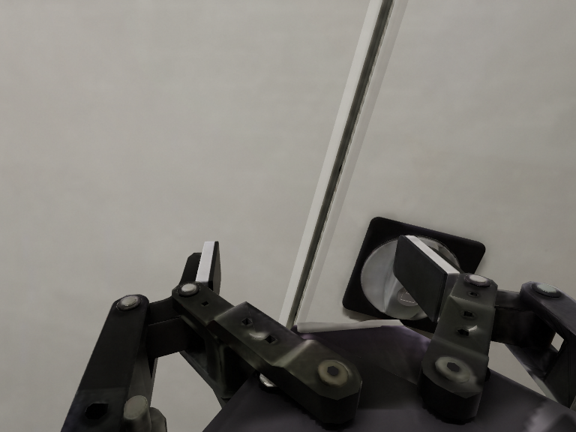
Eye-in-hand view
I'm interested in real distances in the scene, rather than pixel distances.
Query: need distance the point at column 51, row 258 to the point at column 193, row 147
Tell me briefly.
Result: Somewhere around 19.7cm.
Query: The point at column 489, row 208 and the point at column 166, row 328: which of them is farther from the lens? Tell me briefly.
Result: The point at column 489, row 208.
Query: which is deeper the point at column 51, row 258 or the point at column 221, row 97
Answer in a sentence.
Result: The point at column 51, row 258 is more distant.
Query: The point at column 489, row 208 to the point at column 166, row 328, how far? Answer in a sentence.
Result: I'd say 24.8cm.
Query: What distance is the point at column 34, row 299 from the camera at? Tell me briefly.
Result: Roughly 32.4cm from the viewpoint.
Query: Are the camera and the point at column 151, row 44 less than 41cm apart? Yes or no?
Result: yes
